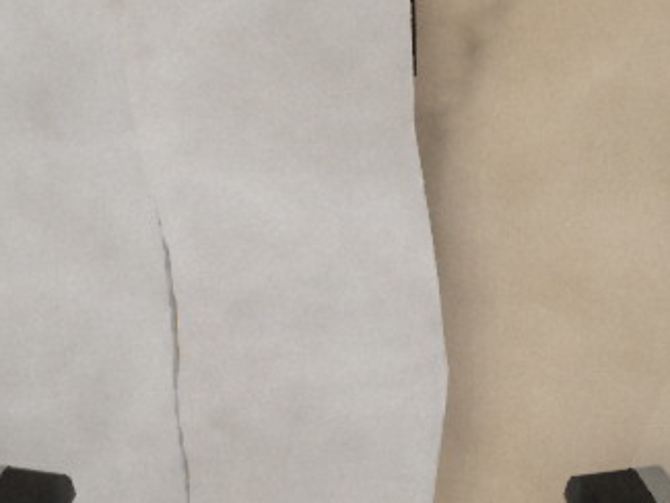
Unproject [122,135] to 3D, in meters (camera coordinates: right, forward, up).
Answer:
(-0.041, 0.112, 0.023)

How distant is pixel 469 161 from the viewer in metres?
0.121

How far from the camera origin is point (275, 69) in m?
0.102

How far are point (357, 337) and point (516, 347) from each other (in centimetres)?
3.4

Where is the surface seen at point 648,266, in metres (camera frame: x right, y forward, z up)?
(0.056, 0.100, -0.003)

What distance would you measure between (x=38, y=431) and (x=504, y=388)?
0.421 feet

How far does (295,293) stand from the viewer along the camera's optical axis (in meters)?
0.125

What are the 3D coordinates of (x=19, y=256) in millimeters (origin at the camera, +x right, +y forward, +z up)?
(-80, 140, -1)

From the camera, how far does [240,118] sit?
0.106m

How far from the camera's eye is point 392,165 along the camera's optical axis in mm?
111

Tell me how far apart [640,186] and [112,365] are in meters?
0.130

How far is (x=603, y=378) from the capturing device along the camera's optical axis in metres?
0.110

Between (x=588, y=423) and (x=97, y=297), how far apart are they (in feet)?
0.383

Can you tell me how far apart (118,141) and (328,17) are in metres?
0.048

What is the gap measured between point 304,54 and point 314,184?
0.024 m

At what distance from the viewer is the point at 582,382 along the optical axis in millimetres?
114

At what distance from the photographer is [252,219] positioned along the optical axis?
0.118 metres

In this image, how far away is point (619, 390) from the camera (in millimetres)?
108
